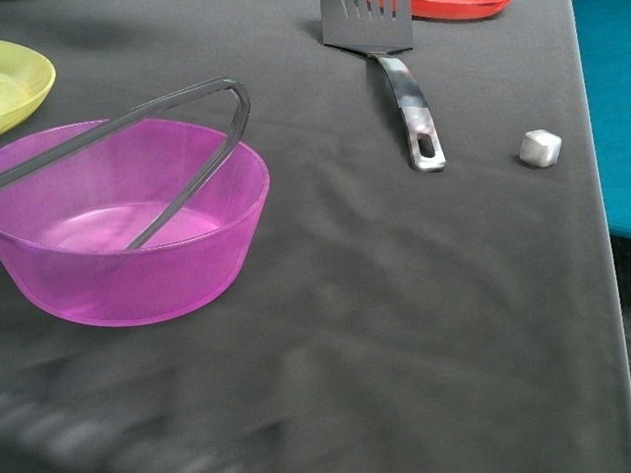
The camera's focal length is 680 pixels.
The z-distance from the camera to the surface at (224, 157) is 30.1 centimeters.
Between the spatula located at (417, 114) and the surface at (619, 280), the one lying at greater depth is the surface at (619, 280).
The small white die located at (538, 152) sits 41.5 centimeters from the camera.
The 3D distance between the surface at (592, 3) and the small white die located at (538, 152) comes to 74.7 centimeters.
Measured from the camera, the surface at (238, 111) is 29.7 centimeters away.
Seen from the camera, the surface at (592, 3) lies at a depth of 103.4 centimeters.
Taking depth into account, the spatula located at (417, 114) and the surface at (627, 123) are 76.0 centimeters apart.
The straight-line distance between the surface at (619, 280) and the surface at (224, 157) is 121.7 centimeters.
